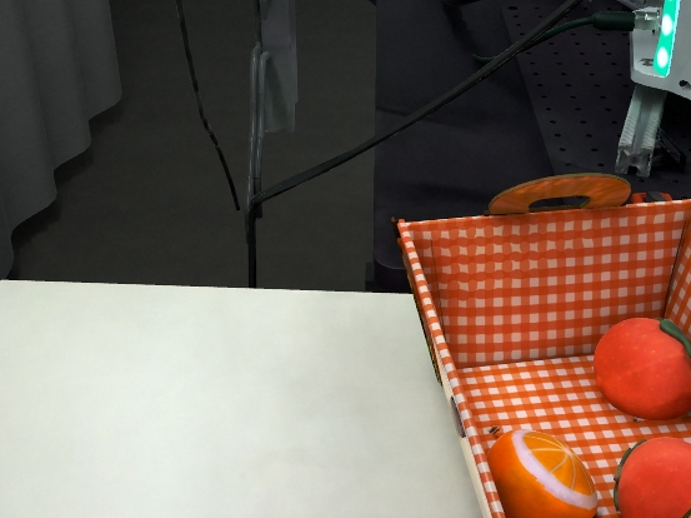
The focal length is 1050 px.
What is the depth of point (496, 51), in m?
1.04
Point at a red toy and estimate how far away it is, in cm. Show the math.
Location: (659, 353)
Opposite edges: (649, 319), (649, 420)
Apparent size = 420 - 319 = 101 px
True size ≈ 5.5 cm
Depth = focal length × true size / apparent size = 1050 × 5.5 / 101 = 57.2 cm
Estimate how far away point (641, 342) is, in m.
0.57
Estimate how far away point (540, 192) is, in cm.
56.7
